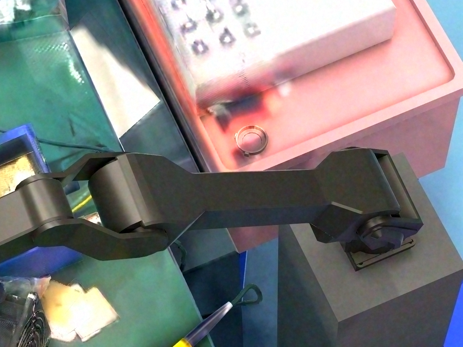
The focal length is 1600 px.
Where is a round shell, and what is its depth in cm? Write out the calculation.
Location: (249, 142)
Edge pixels: (237, 146), (266, 132)
Apparent size = sqrt((266 - 237)^2 + (146 - 132)^2) = 32 px
True size ≈ 3.8 cm
Depth = focal length * true size / apparent size = 1600 * 3.8 / 32 = 190.0 cm
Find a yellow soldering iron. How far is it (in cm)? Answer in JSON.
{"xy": [222, 312], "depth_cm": 156.5}
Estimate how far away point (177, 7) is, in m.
1.889
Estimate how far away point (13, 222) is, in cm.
126.8
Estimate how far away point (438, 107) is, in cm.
194.6
